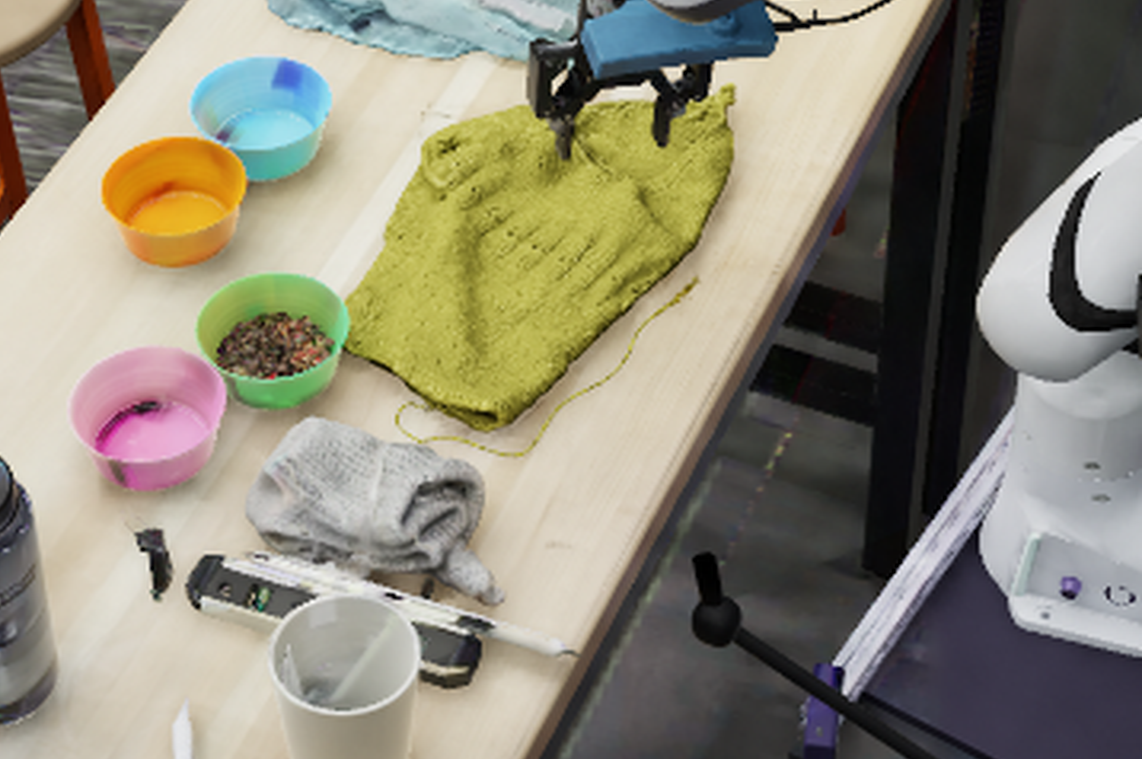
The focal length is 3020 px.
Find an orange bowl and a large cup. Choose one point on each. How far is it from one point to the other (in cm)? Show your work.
Orange bowl: at (164, 212), depth: about 247.8 cm
Large cup: at (330, 687), depth: about 206.3 cm
Difference across the image: about 34.5 cm
Depth difference = 247.8 - 206.3 = 41.5 cm
Straight-line distance = sqrt(difference across the image^2 + depth difference^2) = sqrt(34.5^2 + 41.5^2) = 54.0 cm
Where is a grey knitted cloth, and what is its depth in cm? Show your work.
Location: (326, 511)
Edges: (259, 476), (471, 534)
Span in the image = sqrt((471 - 259)^2 + (534 - 476)^2) = 220 px
Actual span: about 15.9 cm
Distance from the camera = focal length * actual span / span in the image = 3020 * 15.9 / 220 = 218.3 cm
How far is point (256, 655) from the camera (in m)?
2.133
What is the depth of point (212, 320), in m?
2.334
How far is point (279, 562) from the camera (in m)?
2.165
